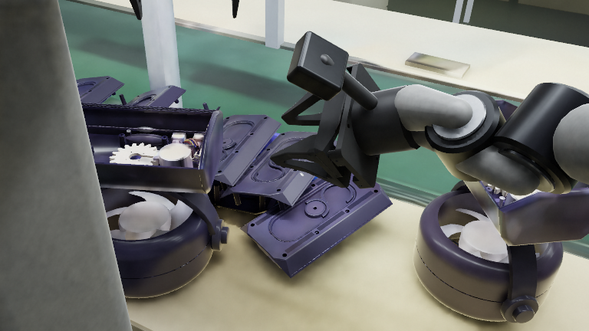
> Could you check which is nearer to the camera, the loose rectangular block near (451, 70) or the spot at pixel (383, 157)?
The spot at pixel (383, 157).
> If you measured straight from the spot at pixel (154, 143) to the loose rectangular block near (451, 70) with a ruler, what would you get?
Around 0.735 m.
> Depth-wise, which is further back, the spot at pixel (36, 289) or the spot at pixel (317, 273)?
The spot at pixel (317, 273).
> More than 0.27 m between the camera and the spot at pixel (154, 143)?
Yes.
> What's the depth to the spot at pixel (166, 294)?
Around 0.613 m.
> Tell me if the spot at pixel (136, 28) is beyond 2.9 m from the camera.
No.
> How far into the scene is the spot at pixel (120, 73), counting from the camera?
Around 1.096 m.
